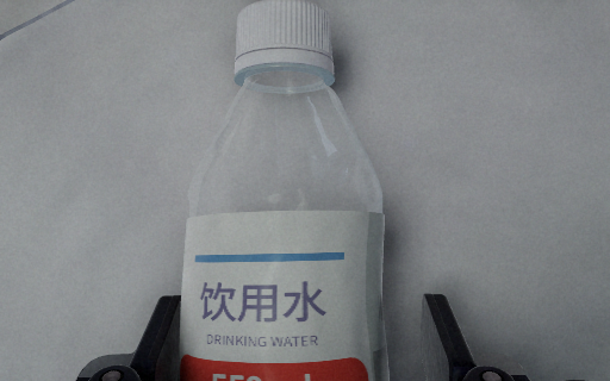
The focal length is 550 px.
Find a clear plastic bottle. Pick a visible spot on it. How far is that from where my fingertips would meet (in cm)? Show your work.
Where the fingertips would meet: at (302, 304), depth ~ 18.7 cm
Clear plastic bottle: at (286, 195), depth ~ 14.5 cm
Forward = object depth - fingertip depth = 14.5 - 18.7 = -4.2 cm
Right of the fingertips ~ -0.4 cm
Down from the fingertips ~ -3.7 cm
Straight-line distance = sqrt(forward**2 + right**2 + down**2) = sqrt((-4.2)**2 + (-0.4)**2 + (-3.7)**2) = 5.6 cm
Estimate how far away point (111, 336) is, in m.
0.205
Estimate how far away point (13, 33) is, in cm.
20.8
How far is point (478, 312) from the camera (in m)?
0.206
